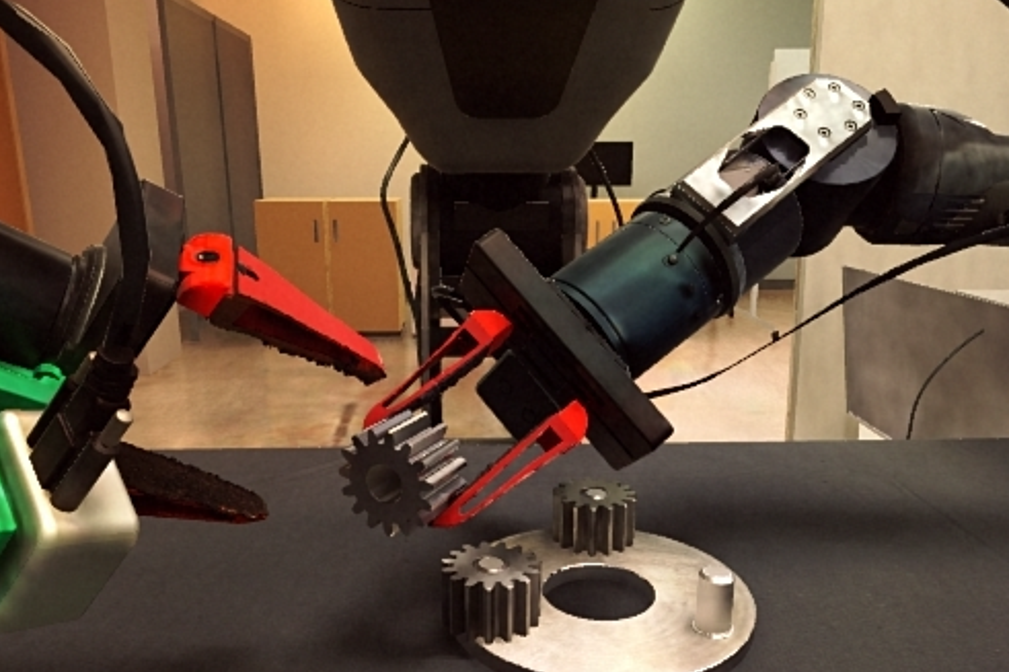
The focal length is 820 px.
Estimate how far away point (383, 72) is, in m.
0.677
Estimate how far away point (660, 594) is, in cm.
36.9
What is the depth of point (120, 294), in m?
0.172
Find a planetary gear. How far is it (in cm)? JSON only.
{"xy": [477, 615], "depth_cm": 33.3}
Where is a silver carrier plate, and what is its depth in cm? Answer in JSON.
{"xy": [664, 638], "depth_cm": 33.6}
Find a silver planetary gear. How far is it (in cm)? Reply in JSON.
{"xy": [387, 486], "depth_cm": 31.4}
